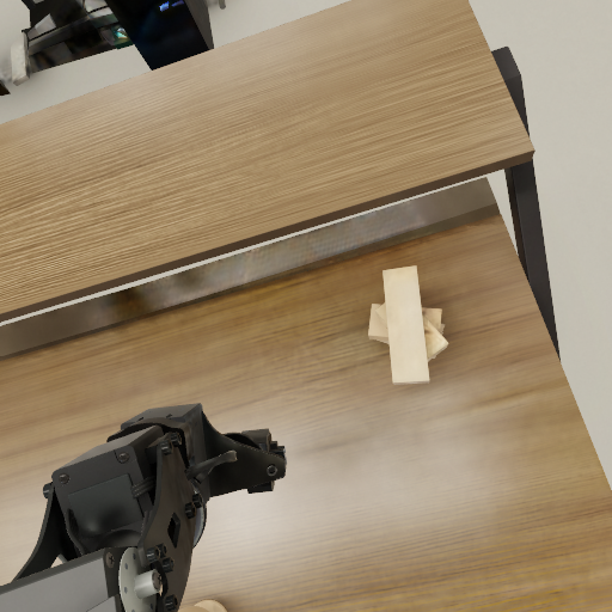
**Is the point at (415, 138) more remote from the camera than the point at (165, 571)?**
yep

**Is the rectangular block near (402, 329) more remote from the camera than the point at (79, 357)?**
nope

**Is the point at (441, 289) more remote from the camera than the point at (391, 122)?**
yep

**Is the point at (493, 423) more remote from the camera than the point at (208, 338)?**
nope

